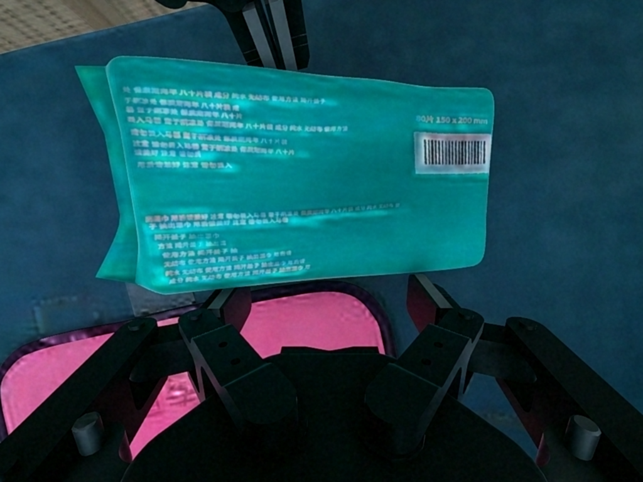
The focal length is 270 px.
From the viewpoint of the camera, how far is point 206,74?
0.105 m

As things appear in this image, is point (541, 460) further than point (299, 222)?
No

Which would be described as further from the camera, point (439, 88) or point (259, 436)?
point (439, 88)

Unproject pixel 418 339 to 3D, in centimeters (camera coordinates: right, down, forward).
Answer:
(2.8, 2.9, 7.9)

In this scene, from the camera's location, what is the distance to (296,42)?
116 mm

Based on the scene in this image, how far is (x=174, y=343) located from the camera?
96mm

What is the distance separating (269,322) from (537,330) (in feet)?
0.503

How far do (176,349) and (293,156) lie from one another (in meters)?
0.087

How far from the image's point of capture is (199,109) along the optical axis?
105mm

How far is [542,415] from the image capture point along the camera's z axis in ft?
0.247

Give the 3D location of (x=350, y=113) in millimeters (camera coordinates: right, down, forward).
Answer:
(12, -56, 118)

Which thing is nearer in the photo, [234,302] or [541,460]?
[541,460]

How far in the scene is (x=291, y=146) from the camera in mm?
115

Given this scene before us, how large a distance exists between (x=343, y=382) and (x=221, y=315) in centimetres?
6.1

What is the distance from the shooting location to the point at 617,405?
63 mm

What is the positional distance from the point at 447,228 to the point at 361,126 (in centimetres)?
6.7

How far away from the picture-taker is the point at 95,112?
118 mm
